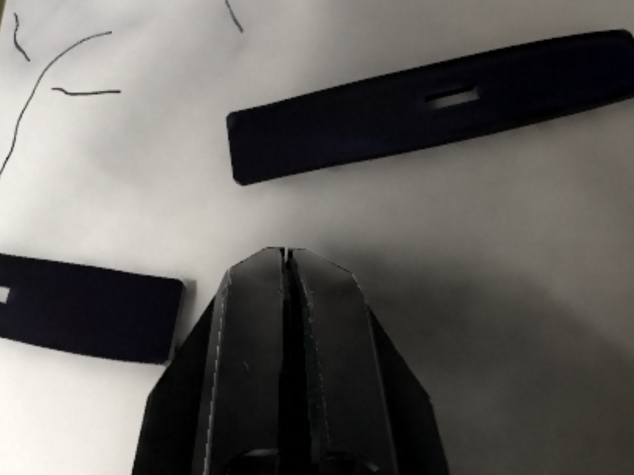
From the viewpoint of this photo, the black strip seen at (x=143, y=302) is 11.5 centimetres away.
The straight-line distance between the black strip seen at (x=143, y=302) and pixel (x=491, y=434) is 7.0 centimetres.
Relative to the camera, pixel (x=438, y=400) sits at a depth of 10.5 centimetres.
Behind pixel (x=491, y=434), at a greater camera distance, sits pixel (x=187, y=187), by 2.4 centimetres.
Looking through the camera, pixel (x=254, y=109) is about 12.6 centimetres away.
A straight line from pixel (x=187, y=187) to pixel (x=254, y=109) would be 2.2 centimetres long.
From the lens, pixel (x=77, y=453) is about 11.0 centimetres away.
